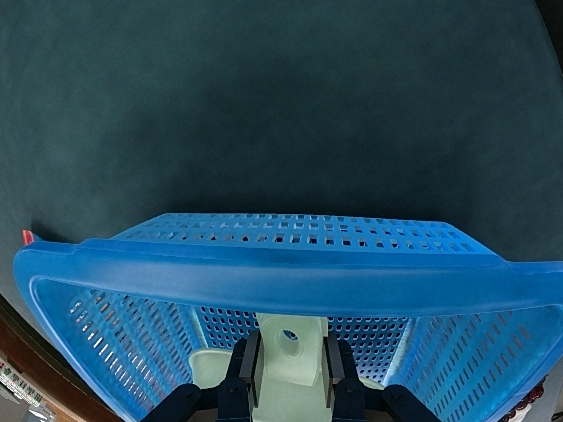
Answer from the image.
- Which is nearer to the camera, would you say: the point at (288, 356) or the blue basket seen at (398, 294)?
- the blue basket seen at (398, 294)
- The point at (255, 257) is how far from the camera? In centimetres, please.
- ~7.2 cm
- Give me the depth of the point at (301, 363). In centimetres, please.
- ~13.8 cm
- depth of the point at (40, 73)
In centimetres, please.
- ~15.1 cm
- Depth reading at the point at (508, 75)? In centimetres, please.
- ~12.0 cm
